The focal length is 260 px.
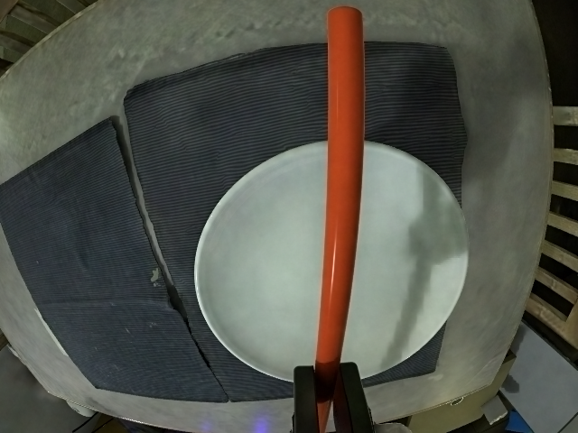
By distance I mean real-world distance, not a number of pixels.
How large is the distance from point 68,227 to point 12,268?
0.789 ft

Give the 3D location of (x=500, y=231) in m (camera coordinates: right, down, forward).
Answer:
(0.264, 0.019, 0.256)

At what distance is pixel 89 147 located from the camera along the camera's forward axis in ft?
0.740

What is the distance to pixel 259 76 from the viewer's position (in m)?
0.208

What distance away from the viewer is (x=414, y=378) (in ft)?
1.108

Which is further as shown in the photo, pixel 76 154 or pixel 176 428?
pixel 176 428

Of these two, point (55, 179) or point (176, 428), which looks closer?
point (55, 179)

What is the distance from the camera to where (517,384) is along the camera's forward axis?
2.957 feet

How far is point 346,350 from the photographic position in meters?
0.138

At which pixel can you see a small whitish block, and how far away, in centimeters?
[498,409], 81.2 centimeters

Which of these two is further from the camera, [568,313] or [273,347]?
[568,313]

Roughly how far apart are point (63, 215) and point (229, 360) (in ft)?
0.954

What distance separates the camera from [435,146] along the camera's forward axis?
0.222 metres

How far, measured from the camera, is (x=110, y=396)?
383mm

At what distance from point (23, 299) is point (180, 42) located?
539mm

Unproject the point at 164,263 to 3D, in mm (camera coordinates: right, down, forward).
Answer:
(-139, 53, 270)

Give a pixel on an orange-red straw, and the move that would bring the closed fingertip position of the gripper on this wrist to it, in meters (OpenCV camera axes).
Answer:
(343, 237), offset (0.000, -0.056, -0.025)

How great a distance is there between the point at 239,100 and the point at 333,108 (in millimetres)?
187

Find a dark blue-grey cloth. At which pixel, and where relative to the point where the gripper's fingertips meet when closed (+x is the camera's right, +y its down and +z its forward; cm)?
[79,218], offset (-26.9, -5.9, 16.5)

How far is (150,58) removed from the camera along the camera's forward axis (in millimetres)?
201
